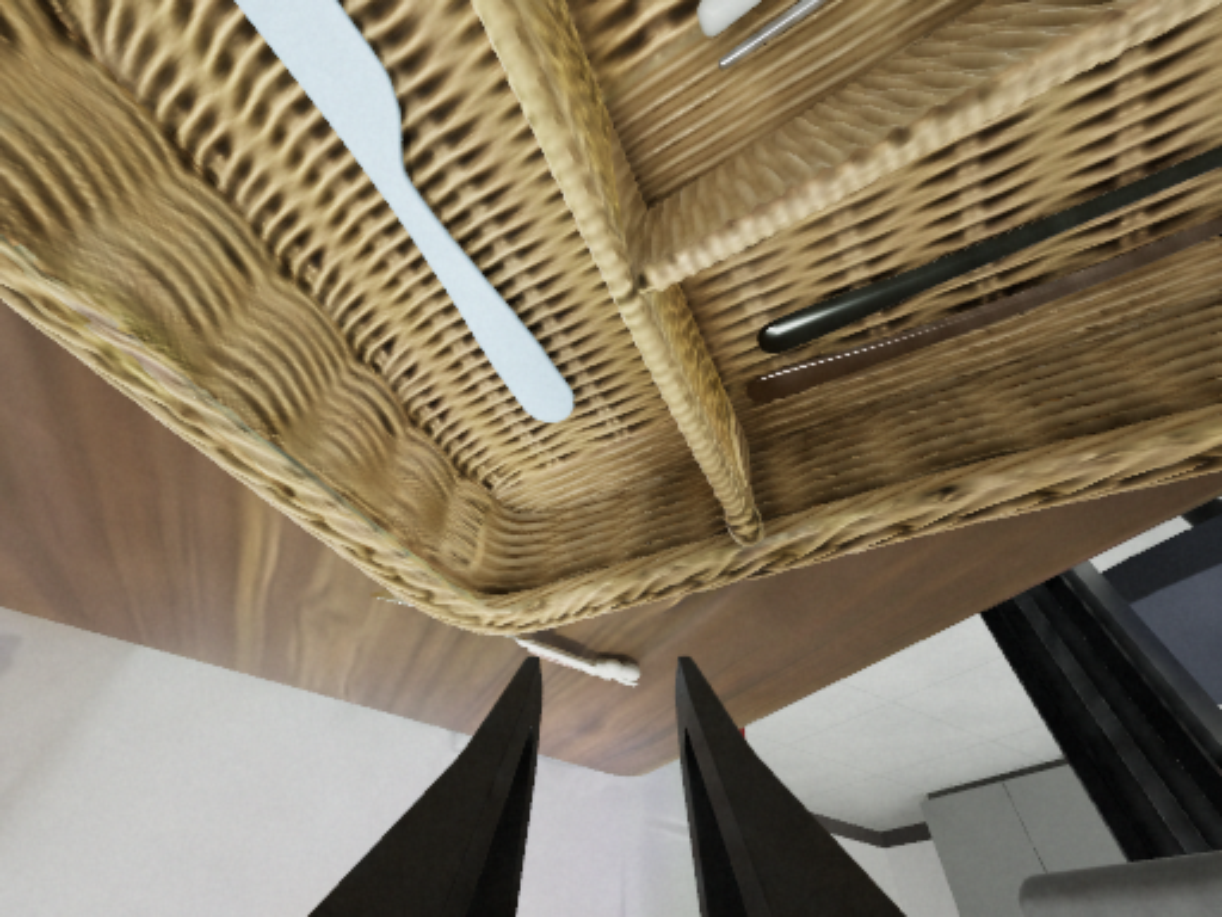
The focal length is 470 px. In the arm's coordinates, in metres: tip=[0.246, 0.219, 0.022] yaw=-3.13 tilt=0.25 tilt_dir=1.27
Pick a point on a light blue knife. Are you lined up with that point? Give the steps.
Light blue knife: at (363, 111)
Where the gripper would land: (627, 438)
Error right in the picture: about -0.074 m
Error up in the picture: about 0.108 m
Picture right, in the arm's axes = (cos(yaw), sin(yaw)) = (cos(-3.13), sin(-3.13)) = (-1.000, -0.012)
Picture up, in the arm's axes = (-sin(yaw), cos(yaw)) = (0.012, -1.000)
Move = error right * picture right + error up * picture up = -0.074 * (-1.000, -0.012) + 0.108 * (0.012, -1.000) = (0.075, -0.107) m
New position = tip + move = (0.246, 0.219) + (0.075, -0.107) = (0.321, 0.112) m
Distance to move = sqrt(0.075^2 + (-0.107)^2) = 0.131 m
Lined up (within 0.02 m)? 0.131 >= 0.02, so no
